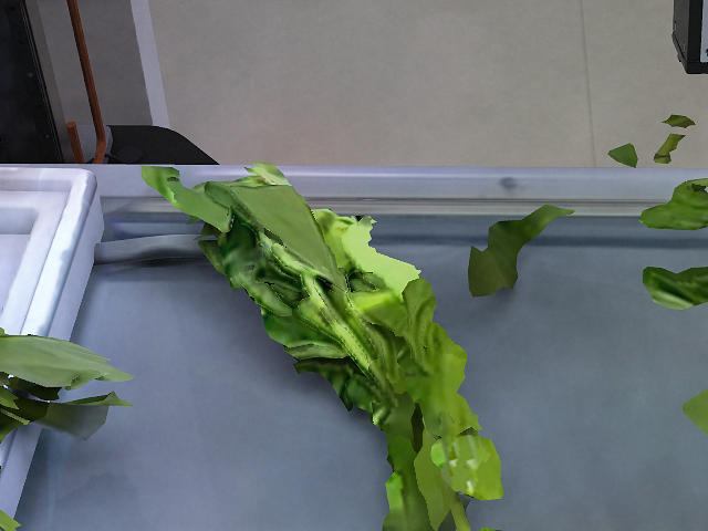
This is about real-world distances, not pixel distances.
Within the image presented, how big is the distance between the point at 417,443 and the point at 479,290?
100 mm

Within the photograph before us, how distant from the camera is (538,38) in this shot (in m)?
2.357

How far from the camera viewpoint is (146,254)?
0.929 metres

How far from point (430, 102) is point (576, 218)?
4.345ft

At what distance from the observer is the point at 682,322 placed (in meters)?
0.877

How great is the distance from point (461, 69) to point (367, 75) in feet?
0.459

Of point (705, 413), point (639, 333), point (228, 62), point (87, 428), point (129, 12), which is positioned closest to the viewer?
point (705, 413)

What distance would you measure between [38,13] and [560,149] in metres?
0.899

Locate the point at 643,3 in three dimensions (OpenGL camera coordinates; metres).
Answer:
(0.445, 0.403, -2.404)

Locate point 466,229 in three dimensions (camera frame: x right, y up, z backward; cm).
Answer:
(6.8, 2.2, -95.2)

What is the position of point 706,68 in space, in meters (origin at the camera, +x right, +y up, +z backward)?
(0.160, 0.090, -0.709)

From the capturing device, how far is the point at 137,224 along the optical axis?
971 millimetres

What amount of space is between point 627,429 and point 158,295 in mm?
283

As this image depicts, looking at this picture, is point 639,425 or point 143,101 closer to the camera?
point 639,425

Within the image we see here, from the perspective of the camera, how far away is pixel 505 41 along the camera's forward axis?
2.356 metres

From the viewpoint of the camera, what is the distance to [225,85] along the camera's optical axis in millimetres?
2314

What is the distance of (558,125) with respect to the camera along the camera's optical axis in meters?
2.218

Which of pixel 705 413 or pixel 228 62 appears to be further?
pixel 228 62

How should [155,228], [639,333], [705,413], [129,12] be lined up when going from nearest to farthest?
[705,413]
[639,333]
[155,228]
[129,12]

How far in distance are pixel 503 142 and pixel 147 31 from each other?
586mm

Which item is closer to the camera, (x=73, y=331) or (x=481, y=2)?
(x=73, y=331)

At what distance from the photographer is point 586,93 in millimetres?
2264

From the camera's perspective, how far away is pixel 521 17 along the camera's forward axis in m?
2.395
